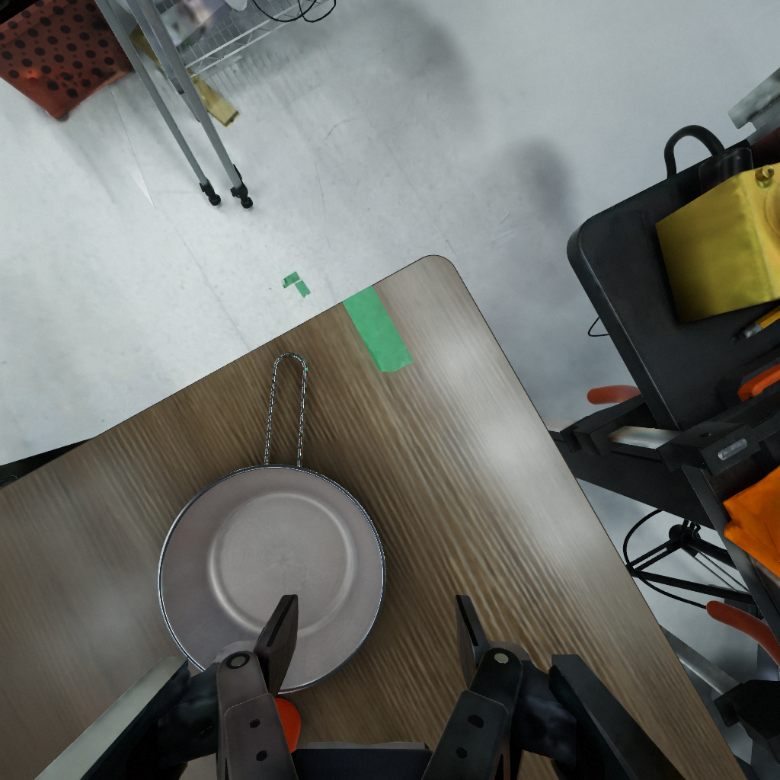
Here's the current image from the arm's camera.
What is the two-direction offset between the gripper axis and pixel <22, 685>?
Left by 23.4 cm and down by 9.0 cm

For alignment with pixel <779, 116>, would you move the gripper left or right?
Right

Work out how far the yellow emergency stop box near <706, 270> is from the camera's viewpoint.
Approximately 21.9 cm

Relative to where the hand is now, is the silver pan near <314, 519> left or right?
Left

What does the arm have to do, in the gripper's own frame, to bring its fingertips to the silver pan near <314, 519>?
Left by 4.5 cm, up by 1.6 cm and forward by 7.6 cm

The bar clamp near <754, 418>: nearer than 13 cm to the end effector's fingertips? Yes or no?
No

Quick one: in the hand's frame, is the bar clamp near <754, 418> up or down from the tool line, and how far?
Up by 8.5 cm

